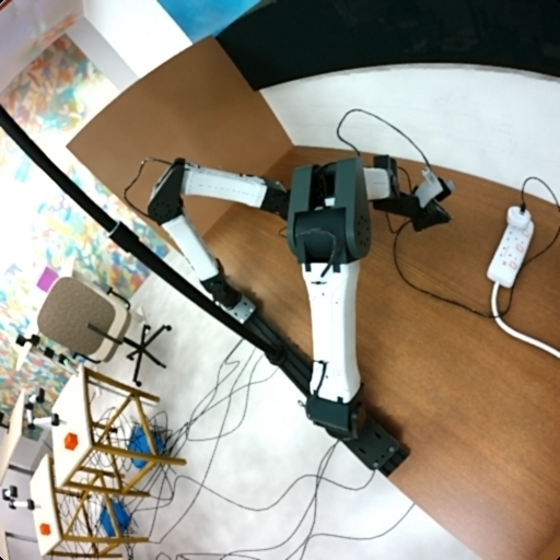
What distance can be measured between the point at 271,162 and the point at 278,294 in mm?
819

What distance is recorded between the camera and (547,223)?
0.44m

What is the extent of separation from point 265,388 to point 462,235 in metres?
1.29

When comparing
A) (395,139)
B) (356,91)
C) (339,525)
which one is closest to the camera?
(356,91)

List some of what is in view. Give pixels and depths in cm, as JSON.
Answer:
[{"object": "white charger adapter", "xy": [514, 217], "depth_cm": 46.0}, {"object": "white power strip", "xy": [506, 253], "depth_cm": 45.9}]

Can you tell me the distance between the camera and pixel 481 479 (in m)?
0.29

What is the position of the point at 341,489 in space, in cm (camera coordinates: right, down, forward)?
(28.3, 96.0, 96.2)

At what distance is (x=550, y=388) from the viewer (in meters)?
0.30

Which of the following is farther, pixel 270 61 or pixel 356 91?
pixel 270 61

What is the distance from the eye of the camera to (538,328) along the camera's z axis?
1.204ft

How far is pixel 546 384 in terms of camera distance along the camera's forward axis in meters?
0.31

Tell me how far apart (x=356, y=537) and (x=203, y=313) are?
1877 mm

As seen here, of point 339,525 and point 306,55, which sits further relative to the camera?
point 339,525

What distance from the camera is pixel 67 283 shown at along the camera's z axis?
1383 millimetres

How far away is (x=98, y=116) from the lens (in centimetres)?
74.8

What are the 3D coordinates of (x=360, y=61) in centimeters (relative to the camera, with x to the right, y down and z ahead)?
(23.1, -62.7, 57.8)

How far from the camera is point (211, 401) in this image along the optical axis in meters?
1.61

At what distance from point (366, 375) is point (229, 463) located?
1244 millimetres
